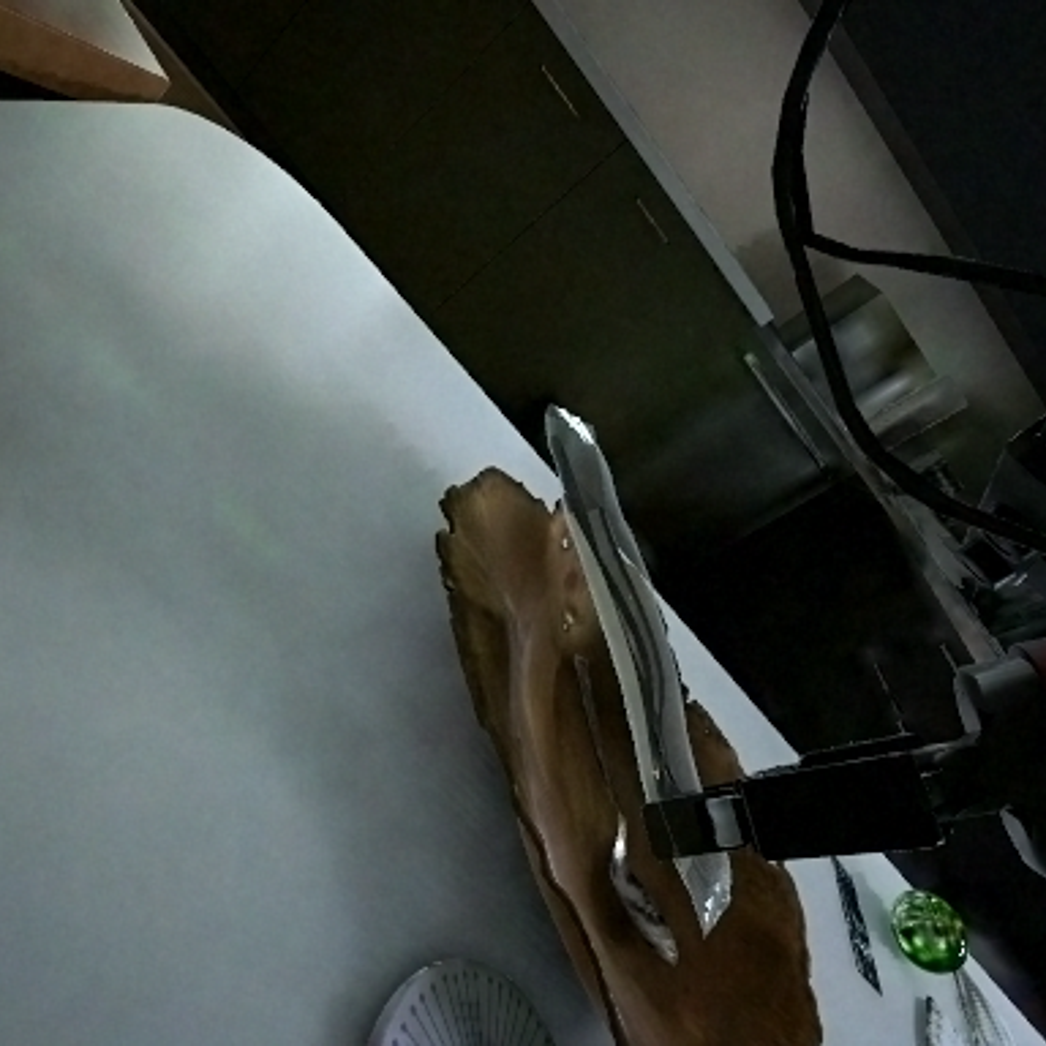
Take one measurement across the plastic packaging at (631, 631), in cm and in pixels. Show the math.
Actual size ~ 17.5 cm
Endpoints: (569, 414), (679, 795)
Size in pixels = sqrt((679 - 569)**2 + (795 - 414)**2) = 397 px
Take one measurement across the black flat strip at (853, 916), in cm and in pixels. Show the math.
Actual size ~ 10.1 cm
Endpoints: (840, 863), (870, 983)
Size in pixels = sqrt((870 - 840)**2 + (983 - 863)**2) = 124 px
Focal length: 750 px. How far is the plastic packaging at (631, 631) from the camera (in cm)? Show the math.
Depth = focal length * actual size / size in pixels = 750 * 17.5 / 397 = 33.1 cm
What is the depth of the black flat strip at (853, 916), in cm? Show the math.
Depth = focal length * actual size / size in pixels = 750 * 10.1 / 124 = 61.1 cm
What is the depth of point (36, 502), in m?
0.246
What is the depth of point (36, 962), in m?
0.181
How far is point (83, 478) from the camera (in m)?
0.265
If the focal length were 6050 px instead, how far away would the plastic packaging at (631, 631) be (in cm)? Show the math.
Depth = focal length * actual size / size in pixels = 6050 * 17.5 / 397 = 266.7 cm
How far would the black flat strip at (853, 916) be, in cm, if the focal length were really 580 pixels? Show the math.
Depth = focal length * actual size / size in pixels = 580 * 10.1 / 124 = 47.2 cm
